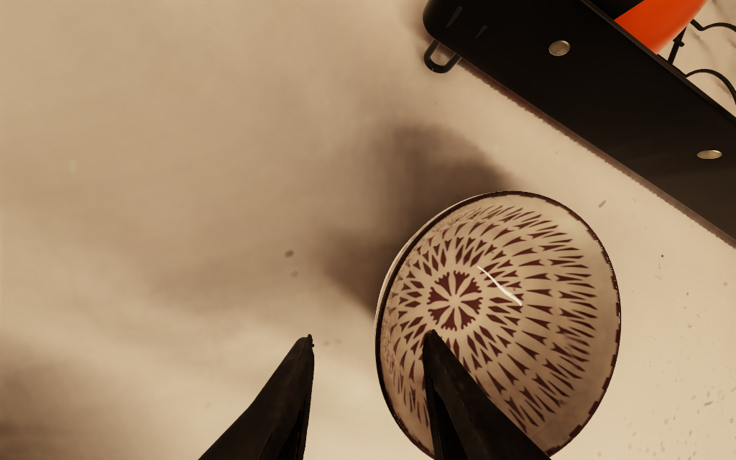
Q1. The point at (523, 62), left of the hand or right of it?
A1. Right.

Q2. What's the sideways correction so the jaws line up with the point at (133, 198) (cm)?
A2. 11.2cm to the left.

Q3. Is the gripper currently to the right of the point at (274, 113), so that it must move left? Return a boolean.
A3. True

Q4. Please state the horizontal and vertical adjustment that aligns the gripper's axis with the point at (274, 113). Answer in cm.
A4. 4.8cm to the left, then 6.9cm up.

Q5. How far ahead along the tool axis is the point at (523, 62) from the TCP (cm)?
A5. 8.3cm.

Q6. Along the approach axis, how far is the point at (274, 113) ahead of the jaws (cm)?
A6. 9.3cm.

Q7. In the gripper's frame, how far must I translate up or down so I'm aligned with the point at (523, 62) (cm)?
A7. 9.2cm up.

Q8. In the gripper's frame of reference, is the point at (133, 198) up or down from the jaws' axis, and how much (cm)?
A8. 3.4cm up.

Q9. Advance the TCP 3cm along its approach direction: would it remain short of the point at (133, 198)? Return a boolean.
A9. True

